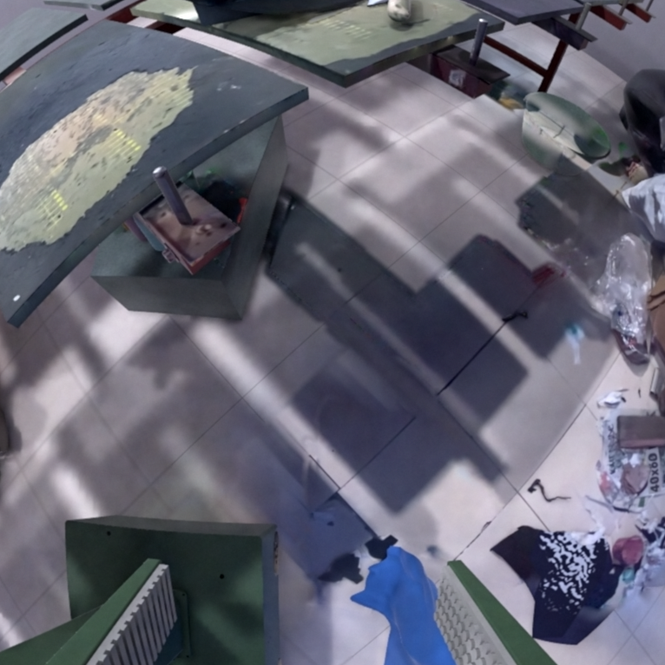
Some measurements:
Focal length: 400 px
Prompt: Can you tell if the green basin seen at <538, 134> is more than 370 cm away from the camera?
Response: no

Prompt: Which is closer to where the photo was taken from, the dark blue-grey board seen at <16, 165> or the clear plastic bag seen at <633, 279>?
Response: the dark blue-grey board

